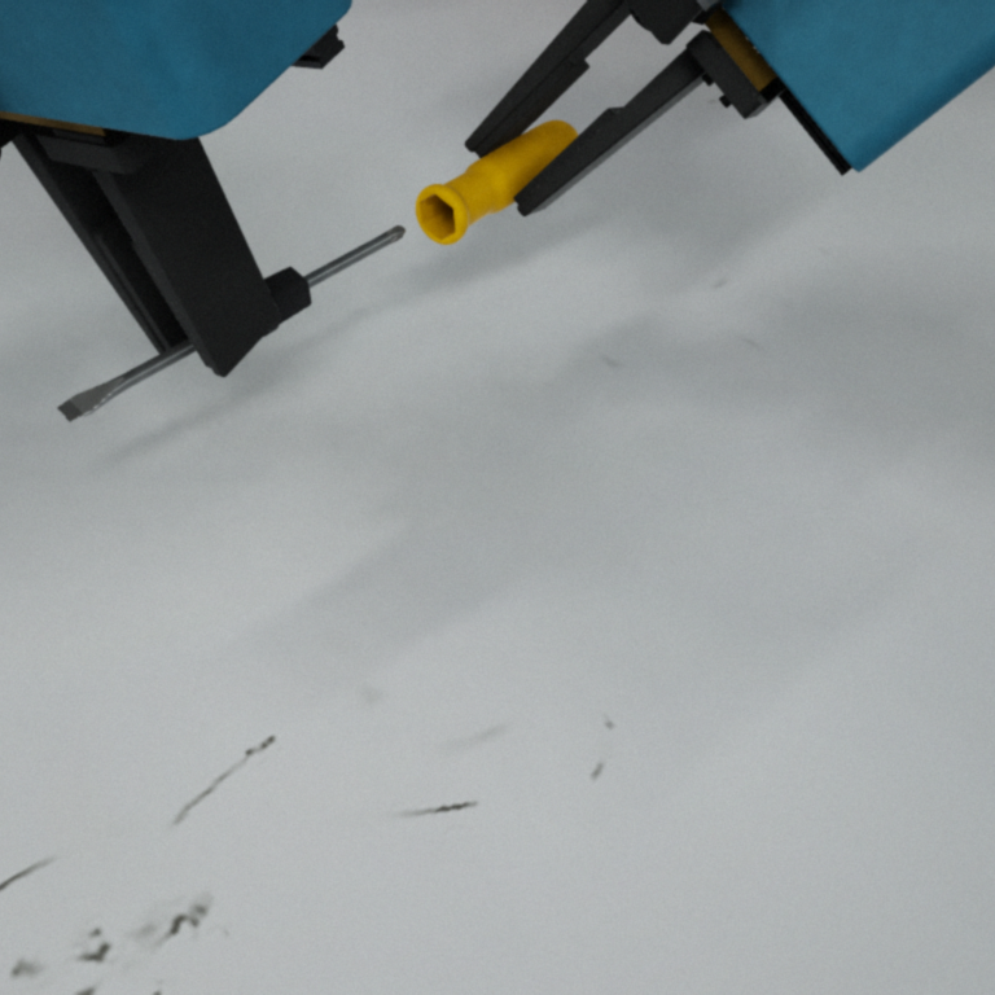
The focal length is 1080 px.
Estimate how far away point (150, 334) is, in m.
0.280
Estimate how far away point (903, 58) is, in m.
0.286
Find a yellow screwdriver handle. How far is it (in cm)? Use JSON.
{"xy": [445, 204], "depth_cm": 34.7}
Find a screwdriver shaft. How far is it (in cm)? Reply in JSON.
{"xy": [292, 288], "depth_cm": 29.3}
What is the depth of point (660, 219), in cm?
50.1
